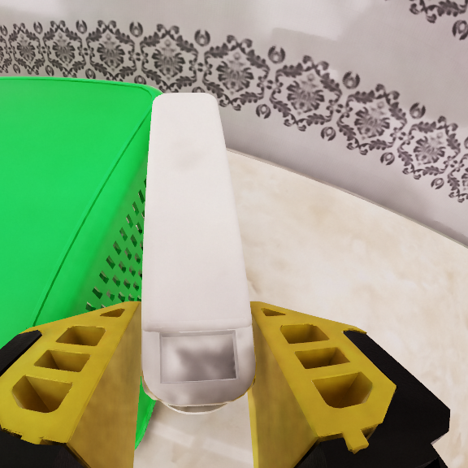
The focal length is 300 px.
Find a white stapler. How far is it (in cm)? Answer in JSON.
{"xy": [195, 377], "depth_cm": 6.6}
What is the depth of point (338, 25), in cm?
15.5
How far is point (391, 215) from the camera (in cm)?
24.3
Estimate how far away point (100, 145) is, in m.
0.14
